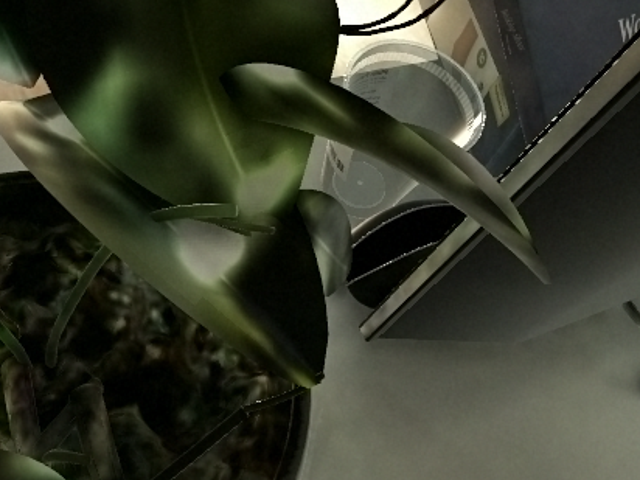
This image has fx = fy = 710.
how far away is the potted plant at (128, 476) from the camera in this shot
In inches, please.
Around 11.8 inches
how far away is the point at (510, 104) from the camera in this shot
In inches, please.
Around 25.2 inches
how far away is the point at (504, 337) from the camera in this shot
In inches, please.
Around 21.9 inches
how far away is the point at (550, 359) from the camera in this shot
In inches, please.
Around 24.9 inches
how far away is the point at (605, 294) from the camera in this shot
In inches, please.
Around 19.4 inches
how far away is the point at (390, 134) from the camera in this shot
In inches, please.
Around 7.1 inches
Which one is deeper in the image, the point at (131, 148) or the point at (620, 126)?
The point at (620, 126)
